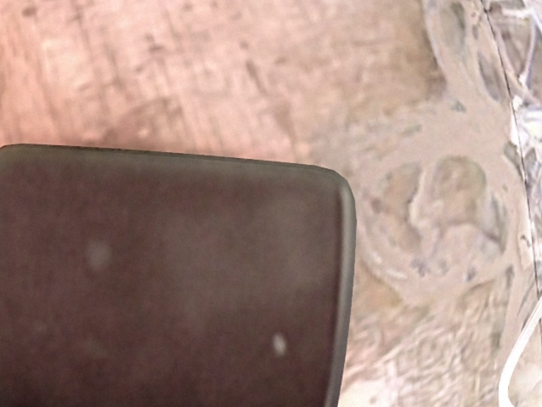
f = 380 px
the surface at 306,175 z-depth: 3 inches
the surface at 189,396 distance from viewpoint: 3 inches
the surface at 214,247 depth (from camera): 3 inches
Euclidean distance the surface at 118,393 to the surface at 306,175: 2 inches
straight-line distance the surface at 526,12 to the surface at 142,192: 6 inches
